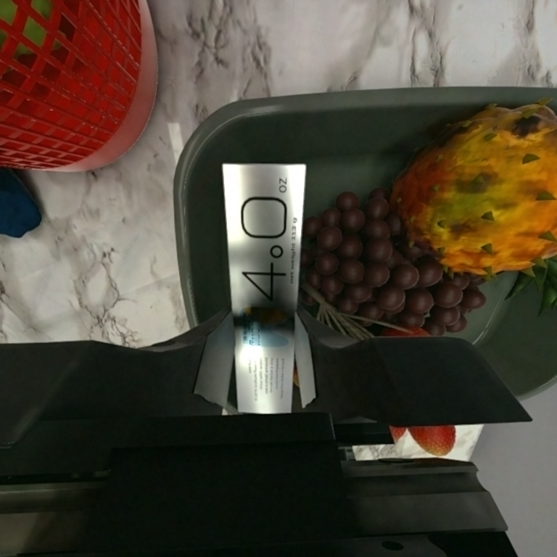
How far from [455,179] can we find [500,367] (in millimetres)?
242

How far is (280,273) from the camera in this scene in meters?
0.116

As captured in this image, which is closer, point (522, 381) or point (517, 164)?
point (517, 164)

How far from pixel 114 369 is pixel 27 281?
10.45 inches

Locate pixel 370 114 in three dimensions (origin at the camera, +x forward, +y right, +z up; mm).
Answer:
(107, 55, 98)

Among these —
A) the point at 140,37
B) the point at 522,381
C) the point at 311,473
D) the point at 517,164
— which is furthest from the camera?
the point at 522,381

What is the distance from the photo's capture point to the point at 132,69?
136 mm

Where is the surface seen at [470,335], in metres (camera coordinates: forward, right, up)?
(0.230, 0.247, -0.073)

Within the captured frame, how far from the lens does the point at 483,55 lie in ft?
0.491

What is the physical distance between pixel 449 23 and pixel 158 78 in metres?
0.235

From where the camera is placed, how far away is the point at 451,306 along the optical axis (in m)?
0.141

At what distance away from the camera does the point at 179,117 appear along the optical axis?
0.150m

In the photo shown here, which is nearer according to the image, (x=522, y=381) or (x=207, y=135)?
(x=207, y=135)

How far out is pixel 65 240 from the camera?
0.566 feet

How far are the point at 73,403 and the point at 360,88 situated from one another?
0.790 feet

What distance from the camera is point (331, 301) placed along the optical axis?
0.563 feet

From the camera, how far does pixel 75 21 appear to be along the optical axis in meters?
0.078
